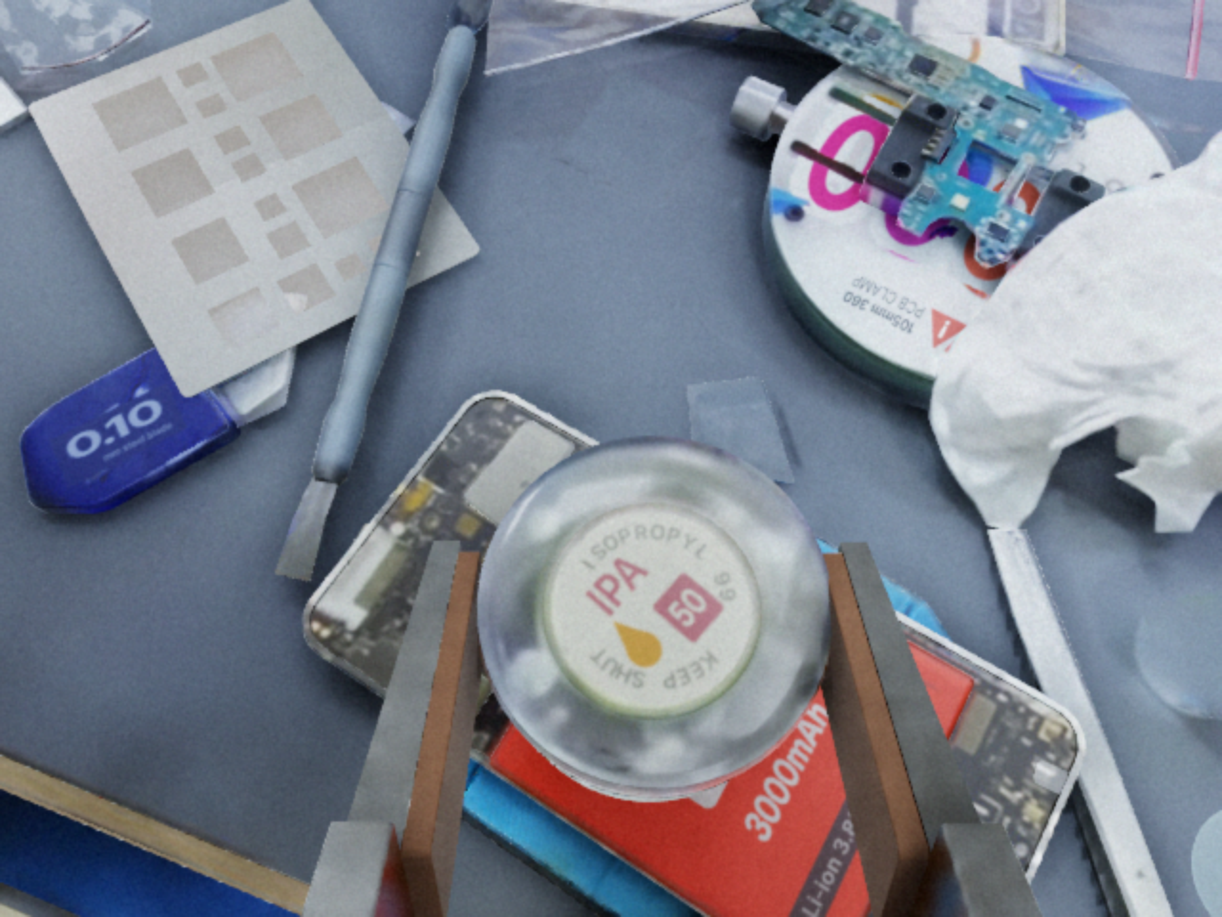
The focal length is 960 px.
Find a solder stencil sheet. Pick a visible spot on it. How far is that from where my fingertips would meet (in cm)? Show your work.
Where the fingertips would meet: at (648, 588), depth ≈ 13.8 cm
Solder stencil sheet: at (243, 121), depth ≈ 26.1 cm
Forward = object depth − fingertip depth = 26.1 − 13.8 = 12.3 cm
Right of the fingertips ≈ -10.6 cm
Down from the fingertips ≈ -11.0 cm
Total distance = √(forward² + right² + down²) = √(12.3² + (-10.6)² + (-11.0)²) = 19.6 cm
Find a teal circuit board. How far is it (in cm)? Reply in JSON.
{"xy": [869, 52], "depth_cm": 24.8}
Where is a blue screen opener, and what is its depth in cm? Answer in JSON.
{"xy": [92, 472], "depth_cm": 22.5}
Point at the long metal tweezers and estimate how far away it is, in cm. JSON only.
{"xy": [1117, 822], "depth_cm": 19.7}
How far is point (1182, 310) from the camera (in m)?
0.194
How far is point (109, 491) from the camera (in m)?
0.224
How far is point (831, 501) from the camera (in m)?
0.229
